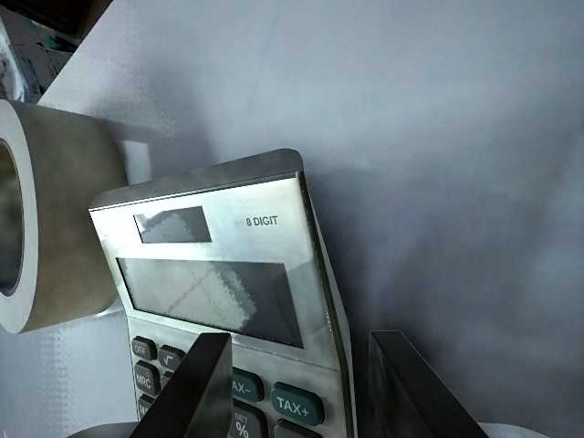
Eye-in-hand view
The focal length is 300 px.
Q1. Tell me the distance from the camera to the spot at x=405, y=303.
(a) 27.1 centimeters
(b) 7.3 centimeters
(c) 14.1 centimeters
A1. b

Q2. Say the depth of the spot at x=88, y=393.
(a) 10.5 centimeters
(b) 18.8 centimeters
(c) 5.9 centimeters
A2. b

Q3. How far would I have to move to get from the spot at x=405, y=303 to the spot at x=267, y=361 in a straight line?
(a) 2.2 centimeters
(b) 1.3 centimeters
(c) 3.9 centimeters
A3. c

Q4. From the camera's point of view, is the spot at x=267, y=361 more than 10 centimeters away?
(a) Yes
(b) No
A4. b

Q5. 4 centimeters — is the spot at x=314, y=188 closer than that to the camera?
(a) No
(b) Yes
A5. a

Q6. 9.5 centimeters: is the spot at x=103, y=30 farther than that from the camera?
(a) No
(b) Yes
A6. b

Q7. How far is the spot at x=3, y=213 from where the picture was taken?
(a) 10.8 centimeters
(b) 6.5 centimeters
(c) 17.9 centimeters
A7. c

